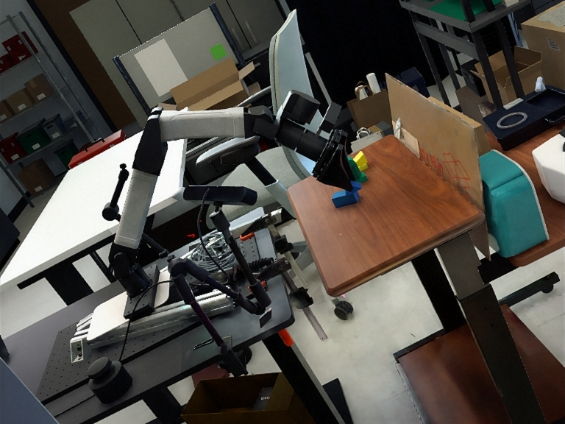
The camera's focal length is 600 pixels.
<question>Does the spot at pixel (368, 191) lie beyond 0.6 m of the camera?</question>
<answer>Yes.</answer>
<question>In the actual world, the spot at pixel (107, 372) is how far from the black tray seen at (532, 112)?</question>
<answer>About 1.27 m.</answer>
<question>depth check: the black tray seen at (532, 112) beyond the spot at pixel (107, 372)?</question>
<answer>Yes.</answer>
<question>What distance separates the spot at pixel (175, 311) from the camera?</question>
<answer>About 1.35 m.</answer>
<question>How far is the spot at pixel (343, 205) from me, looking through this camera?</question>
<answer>About 1.47 m.</answer>
